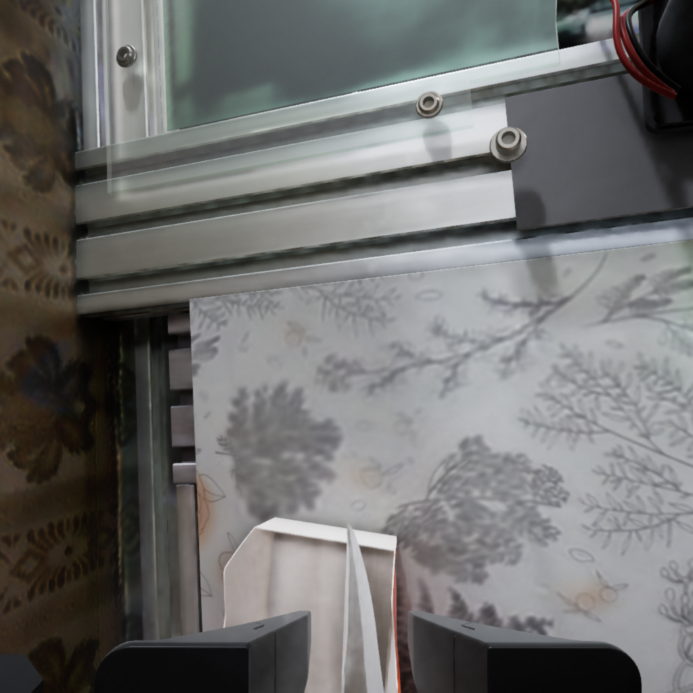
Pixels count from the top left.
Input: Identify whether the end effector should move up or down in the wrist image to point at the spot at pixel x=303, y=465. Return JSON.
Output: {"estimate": "up"}
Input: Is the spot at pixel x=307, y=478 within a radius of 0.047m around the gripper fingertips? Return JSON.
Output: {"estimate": false}
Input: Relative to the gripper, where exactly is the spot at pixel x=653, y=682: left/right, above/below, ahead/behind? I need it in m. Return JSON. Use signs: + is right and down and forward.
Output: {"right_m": 0.111, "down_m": 0.038, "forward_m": 0.034}
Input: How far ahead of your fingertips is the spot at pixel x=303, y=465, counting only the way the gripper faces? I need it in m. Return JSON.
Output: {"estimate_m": 0.075}
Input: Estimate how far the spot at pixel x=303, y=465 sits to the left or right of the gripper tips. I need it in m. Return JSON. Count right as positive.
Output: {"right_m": -0.023}
